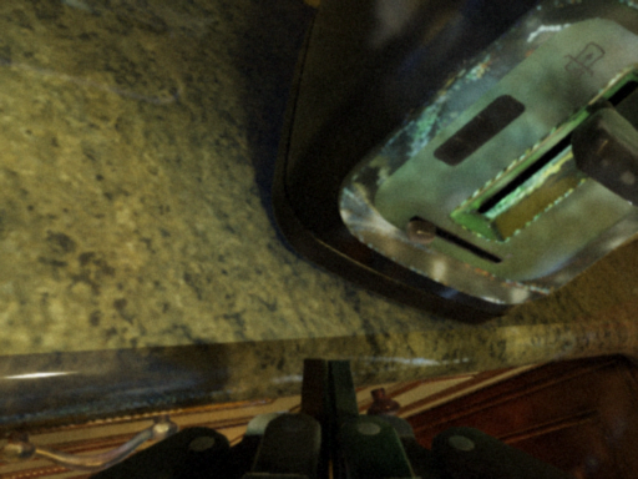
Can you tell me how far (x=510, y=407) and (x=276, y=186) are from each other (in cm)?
47.6

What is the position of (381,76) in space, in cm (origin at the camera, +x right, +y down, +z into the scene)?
(2.5, -6.4, 19.7)

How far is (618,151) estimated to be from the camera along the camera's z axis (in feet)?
0.538

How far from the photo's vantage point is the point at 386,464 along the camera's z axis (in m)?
0.094

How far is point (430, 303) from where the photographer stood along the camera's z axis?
0.269 meters

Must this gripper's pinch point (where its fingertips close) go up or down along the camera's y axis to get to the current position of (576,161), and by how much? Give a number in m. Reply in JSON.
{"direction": "up", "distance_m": 0.072}

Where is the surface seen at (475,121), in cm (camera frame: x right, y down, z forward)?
(5.9, -4.5, 18.9)

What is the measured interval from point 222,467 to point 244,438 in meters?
0.015

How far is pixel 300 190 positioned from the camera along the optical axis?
237 millimetres

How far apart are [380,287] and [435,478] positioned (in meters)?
0.162

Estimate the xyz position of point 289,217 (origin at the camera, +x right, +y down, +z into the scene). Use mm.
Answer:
(-14, -11, 245)

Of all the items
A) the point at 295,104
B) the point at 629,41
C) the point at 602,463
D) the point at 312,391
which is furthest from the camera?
the point at 602,463

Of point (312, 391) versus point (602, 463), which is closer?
point (312, 391)

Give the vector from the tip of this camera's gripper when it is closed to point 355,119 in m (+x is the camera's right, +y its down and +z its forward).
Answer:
(0.013, -0.096, 0.057)

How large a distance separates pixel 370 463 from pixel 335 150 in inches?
5.84

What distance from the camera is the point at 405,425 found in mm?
118

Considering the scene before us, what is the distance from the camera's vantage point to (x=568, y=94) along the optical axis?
0.180m

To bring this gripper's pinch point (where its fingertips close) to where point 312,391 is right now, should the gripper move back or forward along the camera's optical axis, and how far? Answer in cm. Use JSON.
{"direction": "back", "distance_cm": 2.5}

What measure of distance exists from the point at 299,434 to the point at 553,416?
54.1 cm

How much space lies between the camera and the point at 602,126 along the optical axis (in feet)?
0.540

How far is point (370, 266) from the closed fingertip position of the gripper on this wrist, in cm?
10.4

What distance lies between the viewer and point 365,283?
0.849ft

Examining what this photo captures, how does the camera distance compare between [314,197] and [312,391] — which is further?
[314,197]

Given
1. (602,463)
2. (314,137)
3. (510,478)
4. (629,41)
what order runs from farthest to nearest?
(602,463), (314,137), (629,41), (510,478)

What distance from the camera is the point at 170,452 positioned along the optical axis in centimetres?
9.7

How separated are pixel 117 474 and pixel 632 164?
0.174m

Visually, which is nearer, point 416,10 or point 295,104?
point 416,10
